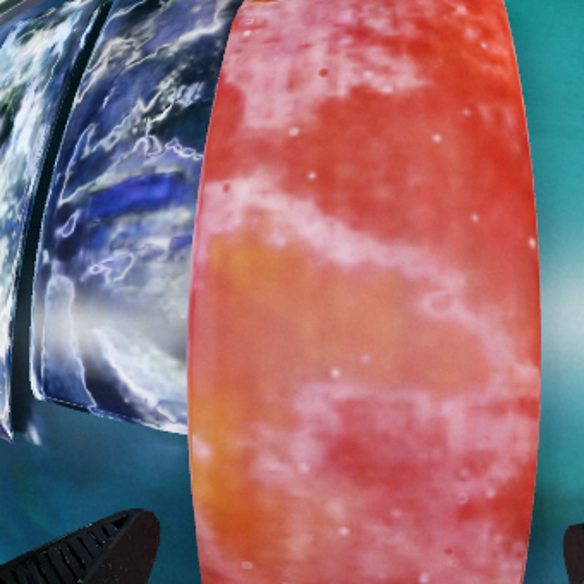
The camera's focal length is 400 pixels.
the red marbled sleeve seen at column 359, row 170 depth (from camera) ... 9.1 cm.
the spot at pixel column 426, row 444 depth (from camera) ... 8.2 cm.
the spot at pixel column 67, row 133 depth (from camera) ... 13.2 cm.
